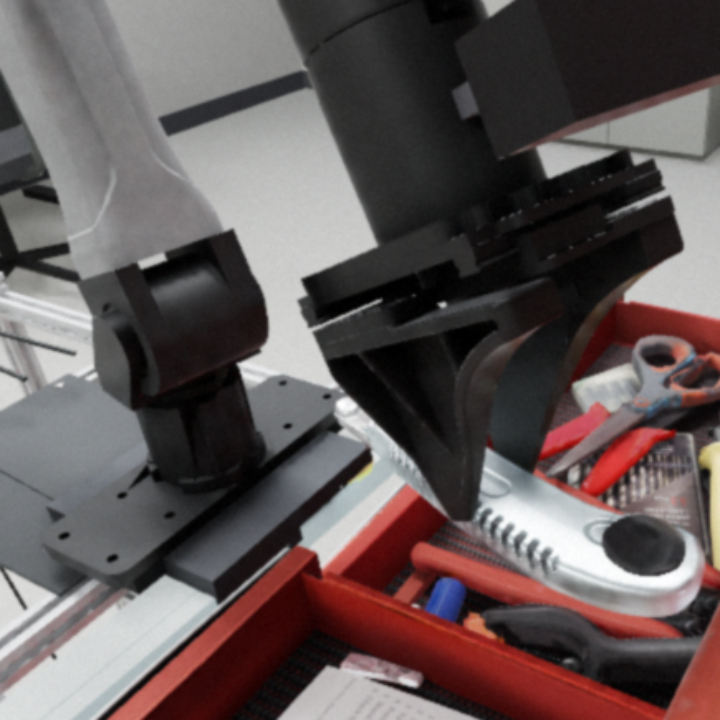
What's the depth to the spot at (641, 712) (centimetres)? 26.2 cm
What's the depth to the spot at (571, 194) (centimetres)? 22.6 cm
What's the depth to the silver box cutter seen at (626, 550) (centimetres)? 27.2 cm
